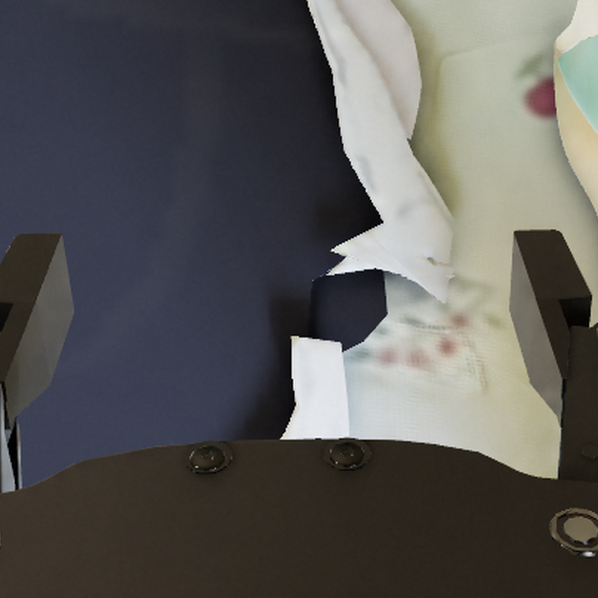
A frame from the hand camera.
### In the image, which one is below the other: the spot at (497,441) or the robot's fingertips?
the spot at (497,441)

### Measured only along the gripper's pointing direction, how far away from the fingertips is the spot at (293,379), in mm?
roughly 142 mm

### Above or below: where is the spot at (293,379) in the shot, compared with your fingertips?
below

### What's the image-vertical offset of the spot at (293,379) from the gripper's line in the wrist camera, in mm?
down: 129 mm

